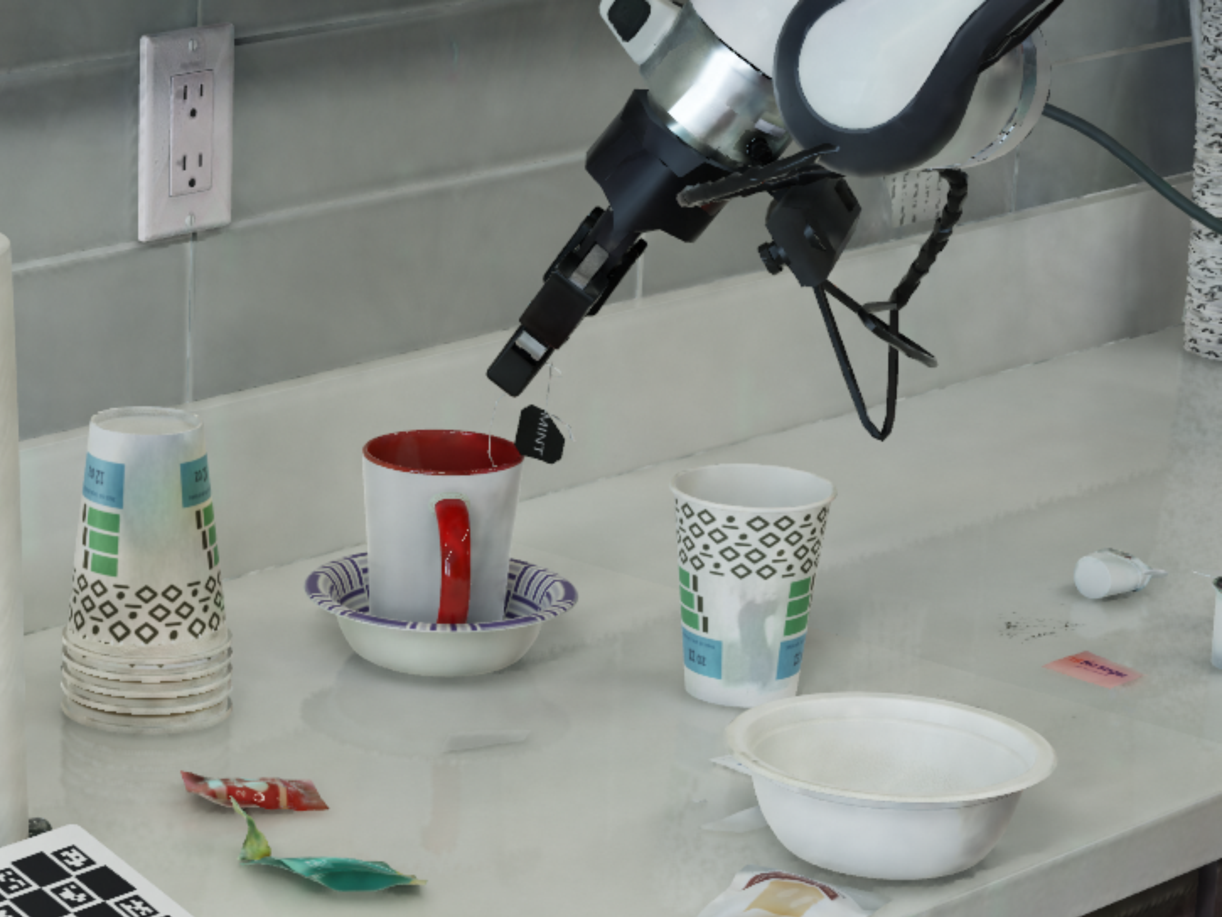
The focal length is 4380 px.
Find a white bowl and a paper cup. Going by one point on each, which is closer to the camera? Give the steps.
White bowl: at (862, 806), depth ~ 205.7 cm
Paper cup: at (774, 528), depth ~ 229.3 cm
Depths: 205.7 < 229.3
Closer to the camera: white bowl
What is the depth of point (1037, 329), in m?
3.065
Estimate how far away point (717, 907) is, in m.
2.041
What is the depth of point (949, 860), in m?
2.078
